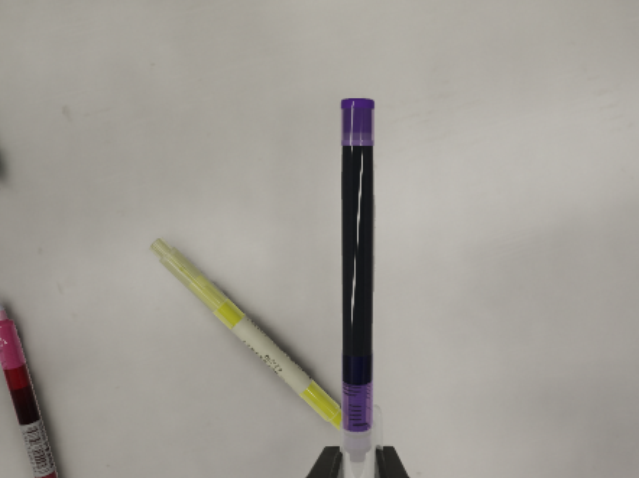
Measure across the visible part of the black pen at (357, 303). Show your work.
True size ≈ 10.1 cm
Opposite edges: (357, 98), (357, 431)
Size in pixels = 431 - 98 = 333 px
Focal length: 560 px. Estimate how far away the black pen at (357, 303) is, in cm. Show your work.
Distance from the camera = focal length · true size / size in pixels = 560 · 10.1 / 333 = 17.0 cm
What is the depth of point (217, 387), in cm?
28.9
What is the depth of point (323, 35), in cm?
24.6
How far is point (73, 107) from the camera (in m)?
0.253
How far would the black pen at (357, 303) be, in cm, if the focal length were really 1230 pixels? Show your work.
Distance from the camera = focal length · true size / size in pixels = 1230 · 10.1 / 333 = 37.3 cm
